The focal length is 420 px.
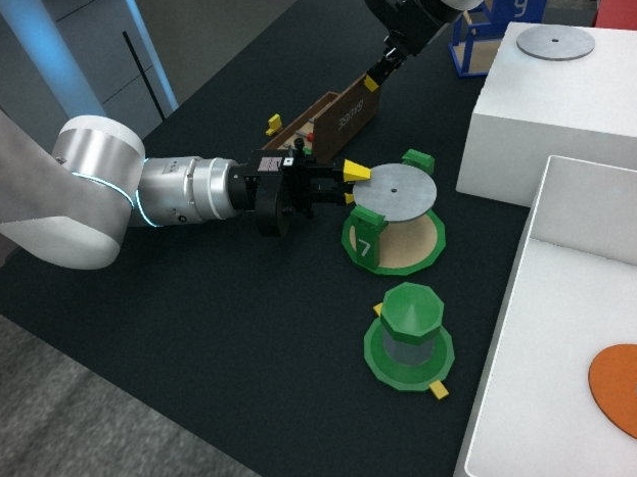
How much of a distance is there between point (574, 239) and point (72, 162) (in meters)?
0.629

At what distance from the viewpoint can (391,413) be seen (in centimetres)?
46.9

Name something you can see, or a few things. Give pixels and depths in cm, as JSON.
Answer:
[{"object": "round green container", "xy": [392, 260], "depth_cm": 59.3}]

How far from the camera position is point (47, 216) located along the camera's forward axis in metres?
0.412

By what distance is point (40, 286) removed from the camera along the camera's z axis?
64.9 centimetres

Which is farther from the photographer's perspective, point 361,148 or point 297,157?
point 361,148

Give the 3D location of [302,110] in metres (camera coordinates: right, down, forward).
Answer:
(-0.034, -0.267, 0.881)

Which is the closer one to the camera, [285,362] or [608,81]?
[285,362]

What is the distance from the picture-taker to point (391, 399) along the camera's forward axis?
0.478 metres

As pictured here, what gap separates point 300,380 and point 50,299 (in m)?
0.408

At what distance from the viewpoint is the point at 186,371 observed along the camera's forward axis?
0.529 m

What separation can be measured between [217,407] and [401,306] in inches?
9.82

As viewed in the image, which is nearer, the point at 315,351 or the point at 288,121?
the point at 315,351

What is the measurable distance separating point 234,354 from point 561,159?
0.463 meters

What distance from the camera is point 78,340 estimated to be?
1.893ft

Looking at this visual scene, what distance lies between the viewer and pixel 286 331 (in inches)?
21.64

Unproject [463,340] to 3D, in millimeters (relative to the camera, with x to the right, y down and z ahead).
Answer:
(178, 125, 514)

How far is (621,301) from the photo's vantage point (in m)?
0.520
